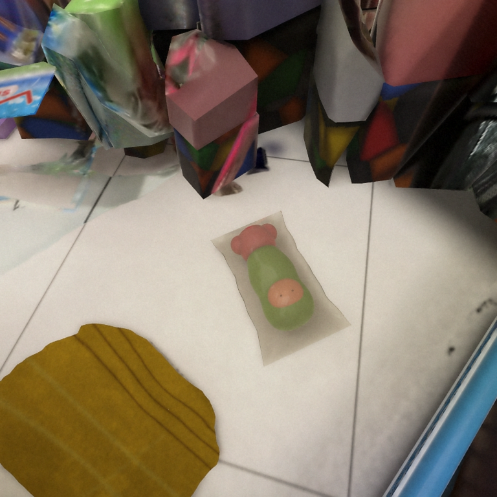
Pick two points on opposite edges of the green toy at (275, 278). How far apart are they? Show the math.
Actual size ≈ 15.2 cm
Edge pixels: (250, 223), (307, 346)
Size in pixels = √((307 - 250)² + (346 - 223)²) = 136 px
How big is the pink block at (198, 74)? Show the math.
Actual size ≈ 12.0 cm
Edge pixels: (174, 35), (232, 129)
Size in pixels = √((232 - 174)² + (129 - 35)²) = 110 px
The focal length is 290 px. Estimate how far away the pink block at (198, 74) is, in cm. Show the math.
Depth = focal length × actual size / size in pixels = 290 × 12.0 / 110 = 31.6 cm
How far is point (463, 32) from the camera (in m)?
0.258
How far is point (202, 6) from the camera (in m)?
0.287
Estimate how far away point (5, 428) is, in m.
0.310
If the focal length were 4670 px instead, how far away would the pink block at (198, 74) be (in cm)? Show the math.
Depth = focal length × actual size / size in pixels = 4670 × 12.0 / 110 = 509.5 cm
